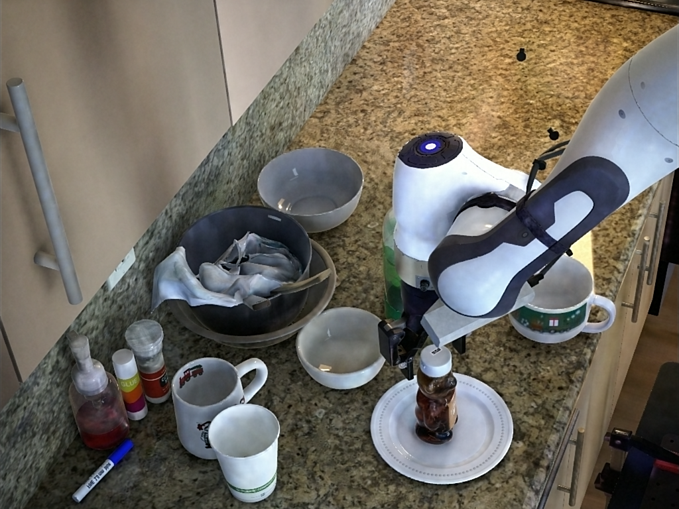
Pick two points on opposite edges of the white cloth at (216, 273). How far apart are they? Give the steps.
Actual size ≈ 21.1 cm
Edge pixels: (152, 288), (295, 256)
Size in the image = √((295 − 152)² + (288 − 256)²) = 147 px
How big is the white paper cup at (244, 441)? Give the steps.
Actual size ≈ 12.8 cm
Edge pixels: (244, 403), (244, 501)
Size in the image = 501 − 403 = 98 px
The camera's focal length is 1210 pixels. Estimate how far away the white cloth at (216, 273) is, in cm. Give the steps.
Depth = focal length × actual size / size in the image = 1210 × 21.1 / 147 = 173.7 cm
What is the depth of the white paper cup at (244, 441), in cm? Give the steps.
Depth = focal length × actual size / size in the image = 1210 × 12.8 / 98 = 158.0 cm
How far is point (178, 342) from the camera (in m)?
1.770
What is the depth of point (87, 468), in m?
1.612
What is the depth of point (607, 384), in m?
2.324
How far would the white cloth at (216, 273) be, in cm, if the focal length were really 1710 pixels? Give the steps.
Depth = focal length × actual size / size in the image = 1710 × 21.1 / 147 = 245.4 cm
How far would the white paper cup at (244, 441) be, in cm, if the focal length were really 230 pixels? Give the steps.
Depth = focal length × actual size / size in the image = 230 × 12.8 / 98 = 30.0 cm
